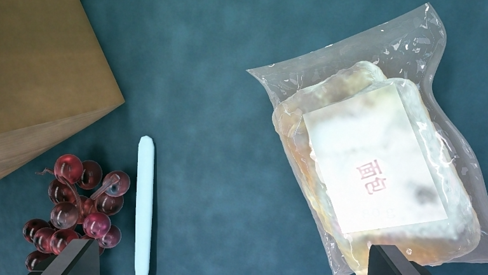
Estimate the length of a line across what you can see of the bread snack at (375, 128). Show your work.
Real size ≈ 12.0 cm
Opposite edges: (342, 40), (426, 265)
Size in the image = √((426 - 342)² + (265 - 40)²) = 240 px
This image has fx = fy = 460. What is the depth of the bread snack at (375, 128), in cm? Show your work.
Distance = focal length · real size / size in the image = 460 · 12.0 / 240 = 23.0 cm
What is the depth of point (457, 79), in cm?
24.4
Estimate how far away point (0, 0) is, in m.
0.268
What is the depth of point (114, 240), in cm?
33.6
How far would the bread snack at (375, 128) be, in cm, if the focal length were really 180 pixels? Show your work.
Distance = focal length · real size / size in the image = 180 · 12.0 / 240 = 9.0 cm
